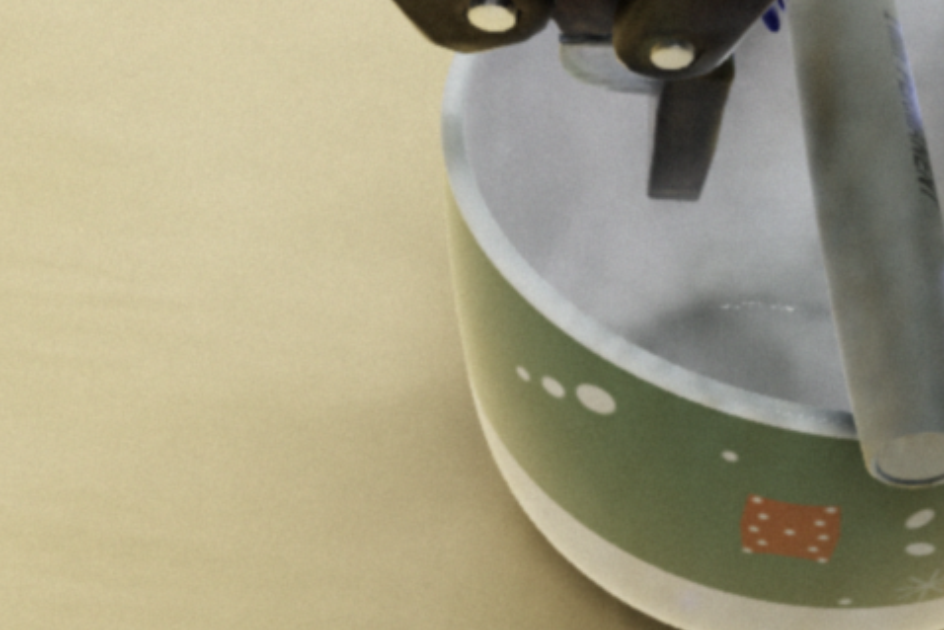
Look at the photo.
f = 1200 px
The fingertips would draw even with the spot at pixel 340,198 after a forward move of 11.5 cm.
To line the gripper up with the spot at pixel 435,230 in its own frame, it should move 7.0 cm left and 3.0 cm up.
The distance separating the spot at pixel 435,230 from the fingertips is 13.5 cm.
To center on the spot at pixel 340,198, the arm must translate left.
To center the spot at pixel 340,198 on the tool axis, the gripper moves 9.4 cm left and 4.0 cm up.
